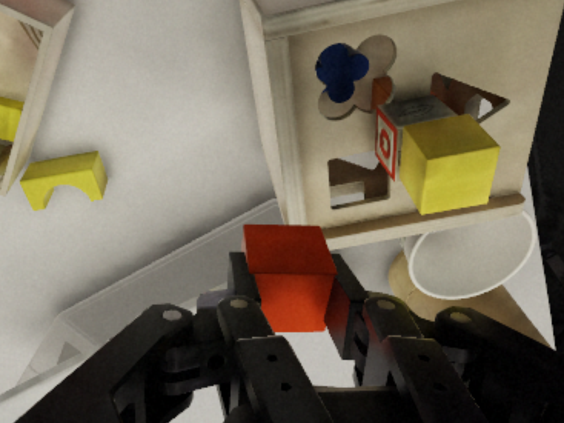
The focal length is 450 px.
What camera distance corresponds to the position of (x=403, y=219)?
11.04 inches

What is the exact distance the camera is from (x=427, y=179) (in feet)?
0.651

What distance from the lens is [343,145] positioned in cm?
25.0

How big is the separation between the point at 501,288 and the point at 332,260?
325mm

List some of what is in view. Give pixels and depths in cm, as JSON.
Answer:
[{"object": "yellow arch block", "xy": [36, 179], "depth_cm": 33.4}, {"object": "yellow cube", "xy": [434, 149], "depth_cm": 19.7}, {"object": "red block", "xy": [300, 302], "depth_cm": 15.8}]

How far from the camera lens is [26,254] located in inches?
16.14

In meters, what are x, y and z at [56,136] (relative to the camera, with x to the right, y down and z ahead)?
(-0.186, -0.062, 0.349)

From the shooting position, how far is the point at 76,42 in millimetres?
312

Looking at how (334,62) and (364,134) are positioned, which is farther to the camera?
(334,62)

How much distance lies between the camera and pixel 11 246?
0.402 meters

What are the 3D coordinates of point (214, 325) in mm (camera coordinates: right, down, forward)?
(-19, 31, 121)

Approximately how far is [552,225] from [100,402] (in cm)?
165.6

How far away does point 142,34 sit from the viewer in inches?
12.55

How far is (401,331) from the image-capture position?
117mm

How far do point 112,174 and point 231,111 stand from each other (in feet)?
0.386

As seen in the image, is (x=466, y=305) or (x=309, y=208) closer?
(x=309, y=208)

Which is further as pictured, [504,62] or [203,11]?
[203,11]

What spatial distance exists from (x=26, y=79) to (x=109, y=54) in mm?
66
